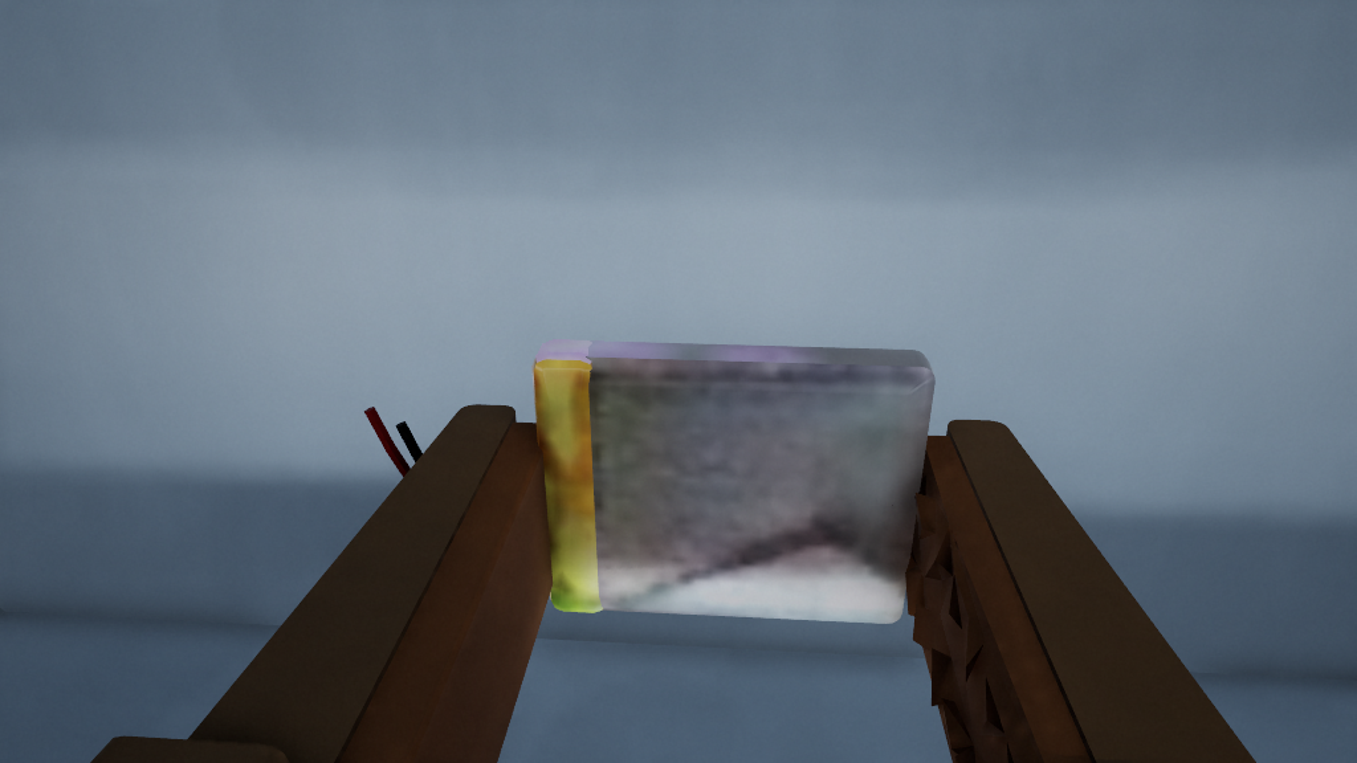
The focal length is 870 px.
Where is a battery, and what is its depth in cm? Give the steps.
Position in the image: (794, 517)
Edge pixels: (544, 476), (920, 487)
Span in pixels = √((920 − 544)² + (487 − 476)²) = 376 px
Actual span ≈ 2.7 cm
Depth = focal length × actual span ÷ span in pixels = 870 × 2.7 ÷ 376 = 6.2 cm
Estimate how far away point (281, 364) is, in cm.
13.3
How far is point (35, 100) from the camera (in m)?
0.118
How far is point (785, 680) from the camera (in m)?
0.145
